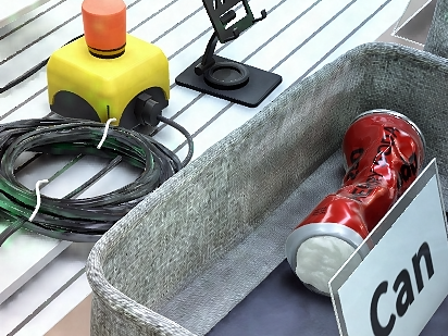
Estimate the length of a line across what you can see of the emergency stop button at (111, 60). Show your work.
Actual size: about 9.8 cm
Endpoints: (55, 50), (169, 71)
Apparent size = sqrt((169 - 55)^2 + (71 - 50)^2) = 116 px
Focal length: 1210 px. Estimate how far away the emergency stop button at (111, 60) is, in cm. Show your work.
Distance = focal length * actual size / apparent size = 1210 * 9.8 / 116 = 102.2 cm
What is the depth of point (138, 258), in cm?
60.7
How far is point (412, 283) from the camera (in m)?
0.643
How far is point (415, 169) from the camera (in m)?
0.719
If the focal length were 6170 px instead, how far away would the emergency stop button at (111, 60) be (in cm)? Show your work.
Distance = focal length * actual size / apparent size = 6170 * 9.8 / 116 = 521.3 cm
